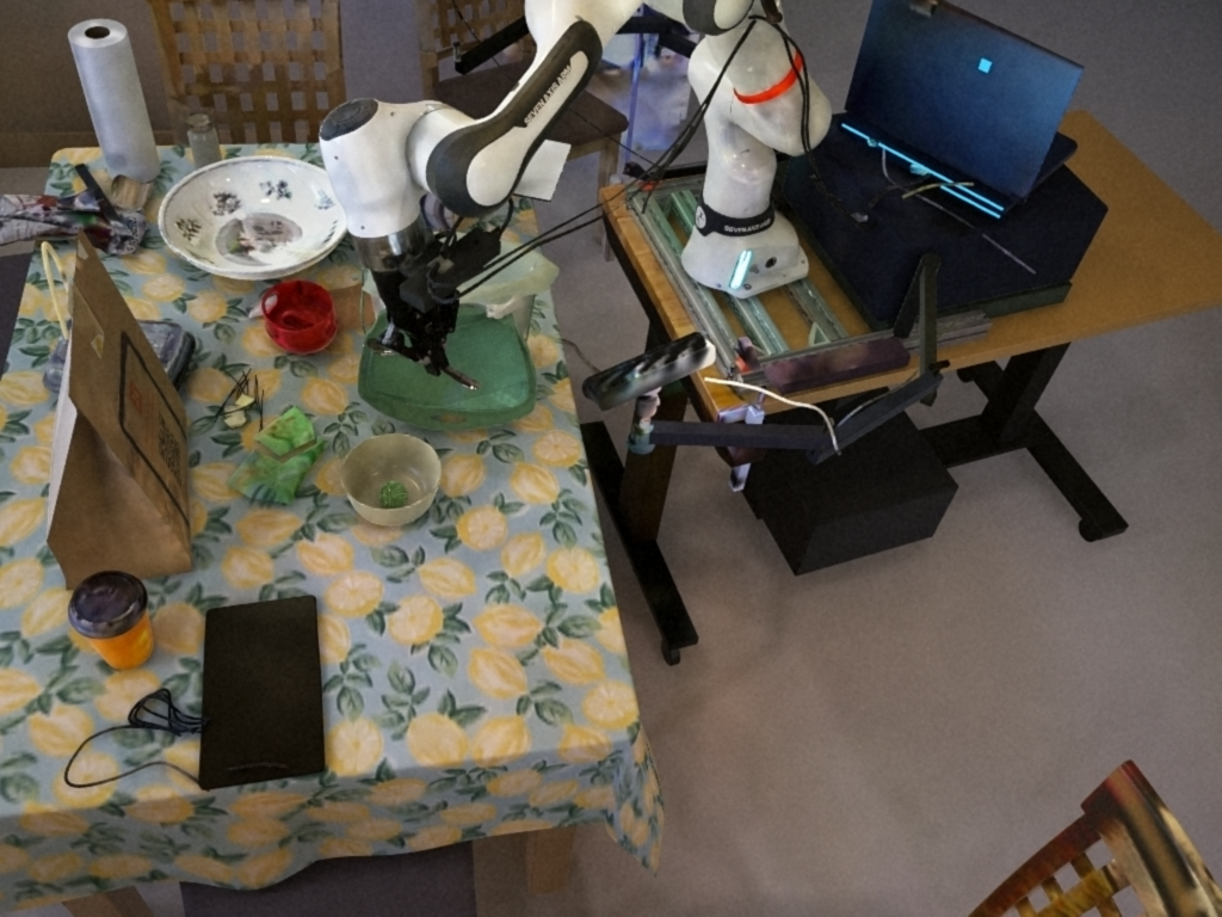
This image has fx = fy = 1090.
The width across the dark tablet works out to 0.15m.
